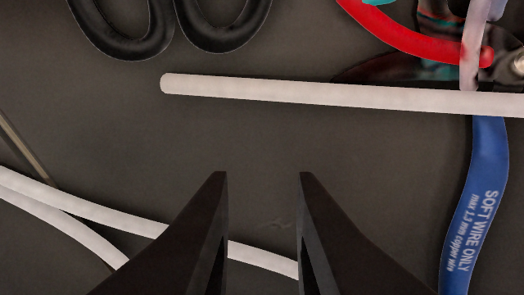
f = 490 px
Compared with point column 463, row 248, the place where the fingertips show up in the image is higher.
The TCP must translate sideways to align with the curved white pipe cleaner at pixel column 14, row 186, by 10 centimeters left.
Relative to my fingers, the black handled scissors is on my left.
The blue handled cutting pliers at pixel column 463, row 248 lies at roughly 18 centimeters from the camera.
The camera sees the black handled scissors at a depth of 15 centimeters.
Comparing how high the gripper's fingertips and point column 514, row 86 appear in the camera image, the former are lower.
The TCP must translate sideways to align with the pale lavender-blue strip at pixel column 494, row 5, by 6 centimeters right.
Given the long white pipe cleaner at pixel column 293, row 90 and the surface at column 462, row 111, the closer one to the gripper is the long white pipe cleaner at pixel column 293, row 90.
